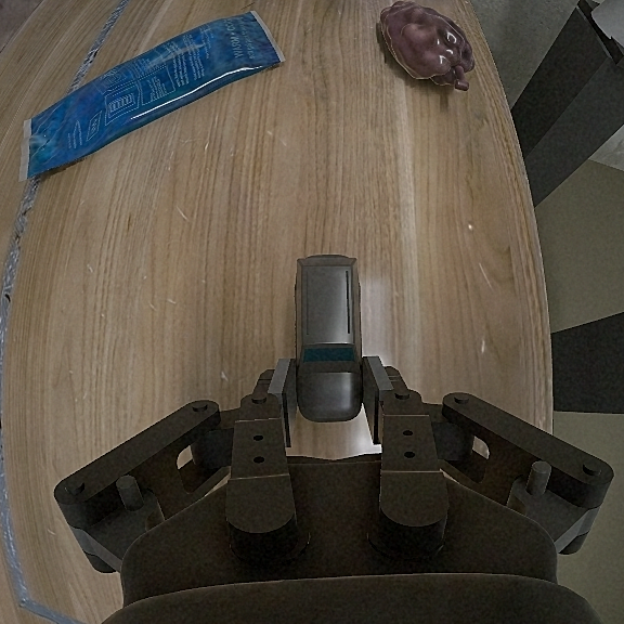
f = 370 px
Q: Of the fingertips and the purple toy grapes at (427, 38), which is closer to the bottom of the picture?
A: The fingertips are nearer the bottom of the picture than the purple toy grapes at (427, 38).
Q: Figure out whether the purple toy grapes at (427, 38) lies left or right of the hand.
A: Right, that's it.
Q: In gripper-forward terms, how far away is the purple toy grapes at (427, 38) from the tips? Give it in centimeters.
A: The purple toy grapes at (427, 38): 14.0 cm.
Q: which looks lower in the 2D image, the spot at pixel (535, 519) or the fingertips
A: In the 2D image, the spot at pixel (535, 519) appears lower than the fingertips.
